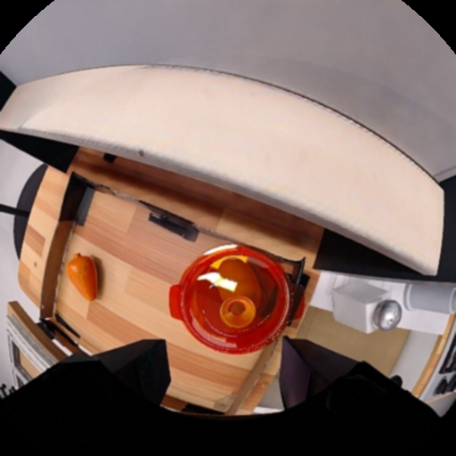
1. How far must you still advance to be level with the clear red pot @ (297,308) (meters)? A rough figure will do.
0.07 meters.
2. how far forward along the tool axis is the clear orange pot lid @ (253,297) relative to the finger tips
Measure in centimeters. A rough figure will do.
6 centimeters.
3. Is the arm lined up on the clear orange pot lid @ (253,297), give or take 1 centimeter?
No.
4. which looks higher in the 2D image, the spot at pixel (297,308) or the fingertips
The spot at pixel (297,308).
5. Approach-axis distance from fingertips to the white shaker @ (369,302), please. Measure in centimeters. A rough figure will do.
5 centimeters.
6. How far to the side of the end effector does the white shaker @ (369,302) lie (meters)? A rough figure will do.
Right by 0.11 meters.
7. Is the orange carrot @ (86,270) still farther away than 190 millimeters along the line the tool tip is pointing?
No.
